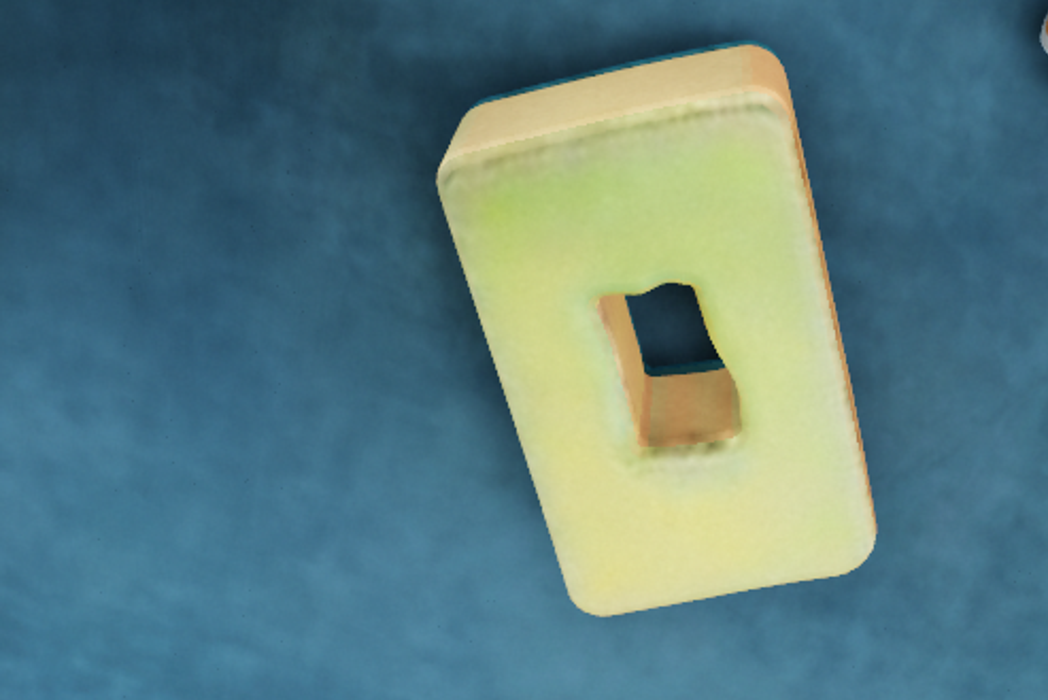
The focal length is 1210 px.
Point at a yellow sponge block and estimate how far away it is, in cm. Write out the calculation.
Pixel: (679, 464)
Edges: (599, 70), (710, 597)
Apparent size = √((710 - 599)² + (597 - 70)²) = 539 px
True size ≈ 11.7 cm
Distance from the camera = focal length × true size / apparent size = 1210 × 11.7 / 539 = 26.3 cm
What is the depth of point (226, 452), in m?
0.30
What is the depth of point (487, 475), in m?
0.30
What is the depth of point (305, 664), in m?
0.32
